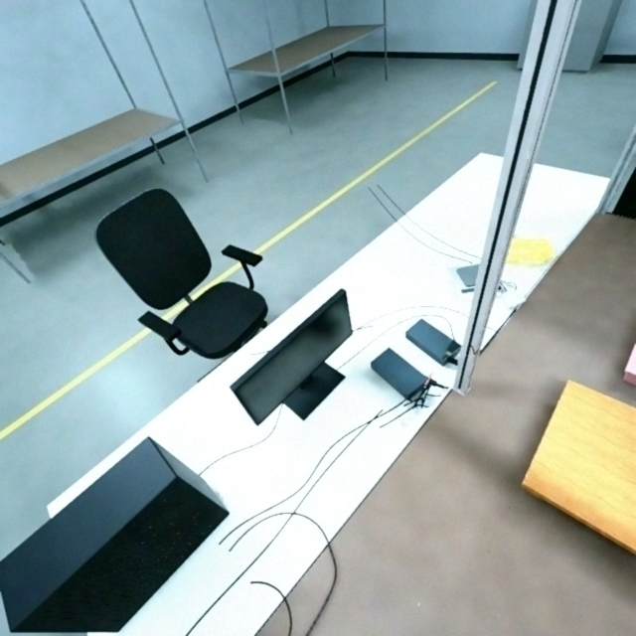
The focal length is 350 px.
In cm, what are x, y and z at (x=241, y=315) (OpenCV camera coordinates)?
(-41.8, -1.4, 191.9)

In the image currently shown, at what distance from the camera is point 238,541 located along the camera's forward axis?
97.5 cm

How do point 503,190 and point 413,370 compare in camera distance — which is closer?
point 503,190

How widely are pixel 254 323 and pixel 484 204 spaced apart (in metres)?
1.359

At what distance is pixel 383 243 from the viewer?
174.2cm

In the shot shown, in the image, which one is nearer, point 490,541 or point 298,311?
point 490,541

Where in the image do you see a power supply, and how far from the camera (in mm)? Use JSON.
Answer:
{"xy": [427, 342], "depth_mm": 1259}

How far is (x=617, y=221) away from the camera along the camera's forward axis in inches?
61.49

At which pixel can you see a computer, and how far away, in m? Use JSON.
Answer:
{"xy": [91, 593], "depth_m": 0.747}

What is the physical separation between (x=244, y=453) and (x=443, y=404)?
2.185ft

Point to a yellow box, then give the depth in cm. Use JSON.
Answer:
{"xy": [550, 254], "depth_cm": 147.0}

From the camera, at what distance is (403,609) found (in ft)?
2.688

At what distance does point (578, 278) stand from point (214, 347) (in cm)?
164.9

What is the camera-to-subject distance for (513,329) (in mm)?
1279

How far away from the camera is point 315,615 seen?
33.04 inches

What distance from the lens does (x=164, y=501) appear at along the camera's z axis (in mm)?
783

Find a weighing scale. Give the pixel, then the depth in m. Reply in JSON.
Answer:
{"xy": [456, 279], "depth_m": 1.451}

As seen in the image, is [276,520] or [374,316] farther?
[374,316]

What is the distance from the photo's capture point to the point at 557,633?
0.751 metres

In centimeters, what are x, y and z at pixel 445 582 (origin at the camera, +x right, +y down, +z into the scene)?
(30.6, 63.5, 83.8)

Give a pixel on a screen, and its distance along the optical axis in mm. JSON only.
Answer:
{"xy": [301, 358], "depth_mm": 1107}

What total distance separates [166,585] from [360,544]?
530 mm
